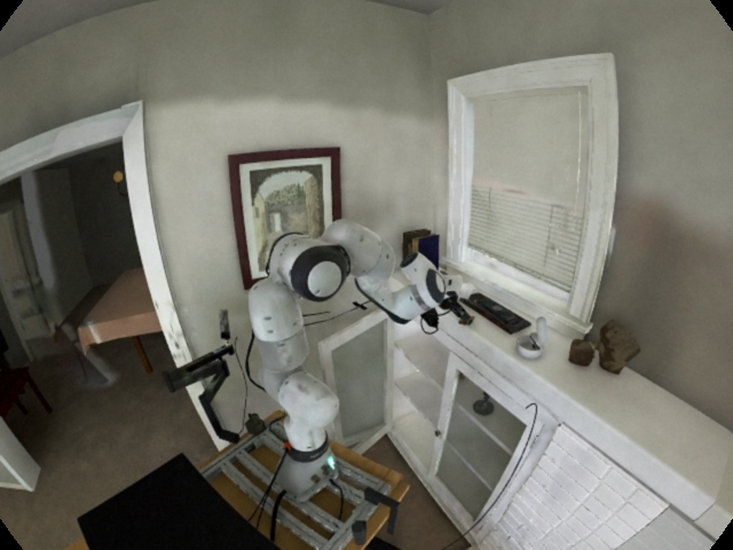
Query: From this vantage point, how far off is the long flat dark tray located at 511,330?
A. 95.5 cm
B. 206.4 cm
Result: A. 95.5 cm
Query: Depth to the white hand controller located at 538,342, please.
A. 81.3 cm
B. 140.7 cm
Result: A. 81.3 cm
Query: Is the large rough rock located at 621,348 in excess of 140 cm from the lens?
A. Yes
B. No
Result: B. No
Query: Please report how much more distance separates the camera from the cabinet located at 477,462 than from the brown rock located at 580,348.
A. 87.2 cm
B. 21.2 cm
C. 54.4 cm
D. 34.0 cm
Result: D. 34.0 cm
Query: how far away is the point at 695,275 from the camera in this shot
A. 46.2 cm
B. 22.6 cm
C. 5.4 cm
D. 11.1 cm
Result: A. 46.2 cm
Query: Which is further off, the point at 320,107 or the point at 609,276?
A. the point at 320,107
B. the point at 609,276
Result: A. the point at 320,107
Query: Determine whether the point at 399,49 is located at a distance greater than 200 cm from the camera.
A. Yes
B. No
Result: B. No
Query: I'd like the distance from the camera to the point at 180,549.
A. 38.2 cm
B. 180.5 cm
C. 83.0 cm
D. 392.4 cm
Result: A. 38.2 cm
